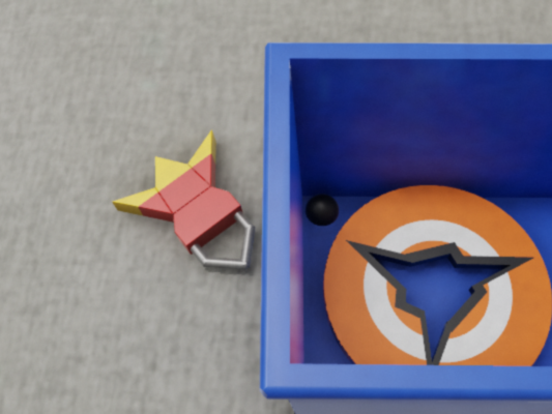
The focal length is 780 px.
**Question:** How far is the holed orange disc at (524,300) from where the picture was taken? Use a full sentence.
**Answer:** Along the camera's viewing axis, the holed orange disc at (524,300) is 21.3 cm out.

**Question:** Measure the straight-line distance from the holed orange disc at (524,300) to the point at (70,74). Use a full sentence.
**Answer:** The direct distance between the holed orange disc at (524,300) and the point at (70,74) works out to 16.3 cm.

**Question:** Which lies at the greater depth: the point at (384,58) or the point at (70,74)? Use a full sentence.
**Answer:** Of the point at (384,58) and the point at (70,74), the more distant from the viewpoint is the point at (70,74).

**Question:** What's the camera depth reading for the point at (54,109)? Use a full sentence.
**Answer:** The estimated depth of the point at (54,109) from the camera is 25.9 cm.

